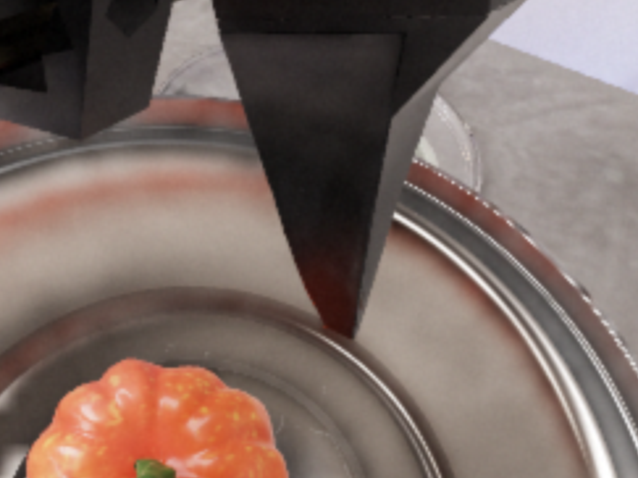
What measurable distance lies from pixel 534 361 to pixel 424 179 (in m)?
0.068

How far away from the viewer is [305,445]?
0.653ft

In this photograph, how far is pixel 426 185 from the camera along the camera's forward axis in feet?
0.615

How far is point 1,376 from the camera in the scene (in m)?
0.190

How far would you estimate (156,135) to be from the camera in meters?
0.183

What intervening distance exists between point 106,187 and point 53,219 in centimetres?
2.1

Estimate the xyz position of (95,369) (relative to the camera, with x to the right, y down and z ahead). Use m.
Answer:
(-0.093, 0.055, 0.203)

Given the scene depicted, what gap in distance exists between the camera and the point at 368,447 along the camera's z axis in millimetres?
205

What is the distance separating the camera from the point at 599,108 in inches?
20.16

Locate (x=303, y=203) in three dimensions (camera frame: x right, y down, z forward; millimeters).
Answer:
(-5, -6, 124)

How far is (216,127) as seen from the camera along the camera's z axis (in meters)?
0.191

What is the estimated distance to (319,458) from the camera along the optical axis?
0.197 meters

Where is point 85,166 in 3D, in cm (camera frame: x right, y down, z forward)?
(-7.6, -2.1, 17.2)

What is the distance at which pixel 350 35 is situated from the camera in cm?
10.3

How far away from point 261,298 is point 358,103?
143 millimetres
